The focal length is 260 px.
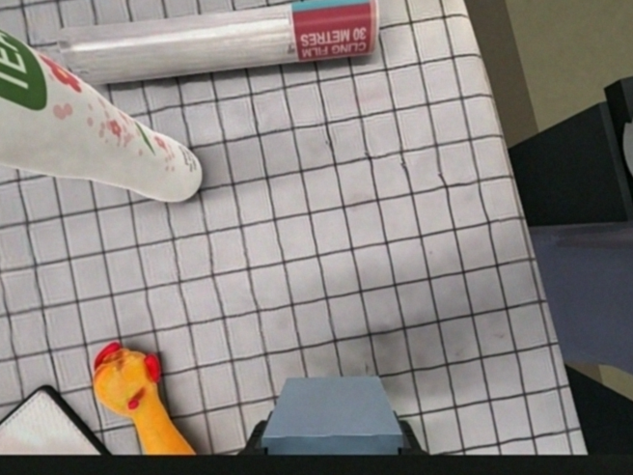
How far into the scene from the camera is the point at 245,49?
26.1 centimetres

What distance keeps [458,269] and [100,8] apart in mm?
503

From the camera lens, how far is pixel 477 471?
0.095 ft

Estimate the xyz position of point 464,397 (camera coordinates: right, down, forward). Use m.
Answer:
(0.167, 0.177, 0.284)

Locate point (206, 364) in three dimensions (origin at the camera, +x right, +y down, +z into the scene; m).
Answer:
(-0.119, 0.140, 0.302)

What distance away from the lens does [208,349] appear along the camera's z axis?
302 mm

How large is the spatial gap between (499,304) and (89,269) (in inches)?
18.08

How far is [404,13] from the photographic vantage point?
0.29 m

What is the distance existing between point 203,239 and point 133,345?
139 millimetres

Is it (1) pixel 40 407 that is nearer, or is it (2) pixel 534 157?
(1) pixel 40 407

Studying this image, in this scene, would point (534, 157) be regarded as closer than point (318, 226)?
No

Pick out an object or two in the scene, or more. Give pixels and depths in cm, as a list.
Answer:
- orange rubber chicken (137, 398): 27.4 cm
- white bottle (49, 137): 14.1 cm

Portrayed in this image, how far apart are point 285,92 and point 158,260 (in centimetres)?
23.6

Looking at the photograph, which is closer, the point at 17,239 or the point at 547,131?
the point at 17,239

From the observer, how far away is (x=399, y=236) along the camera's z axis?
0.29 m

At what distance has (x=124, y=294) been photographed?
308mm

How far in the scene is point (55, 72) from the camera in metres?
0.14

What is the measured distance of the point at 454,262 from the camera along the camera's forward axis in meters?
0.28
